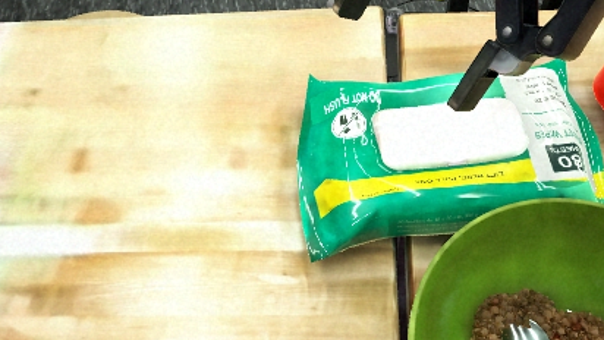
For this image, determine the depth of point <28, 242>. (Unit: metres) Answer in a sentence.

The estimated depth of point <28, 242> from the camera is 0.454 m.

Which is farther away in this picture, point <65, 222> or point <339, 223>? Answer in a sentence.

Between point <65, 222> and point <339, 223>, the more distant from the lens is point <65, 222>.

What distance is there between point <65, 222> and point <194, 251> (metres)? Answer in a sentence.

The 3D distance between point <65, 222> and point <194, 251> comes to 0.119 m.

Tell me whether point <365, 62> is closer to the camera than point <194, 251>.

no

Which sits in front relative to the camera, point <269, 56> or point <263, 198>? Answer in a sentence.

For point <269, 56> versus point <263, 198>, closer to the camera is point <263, 198>.

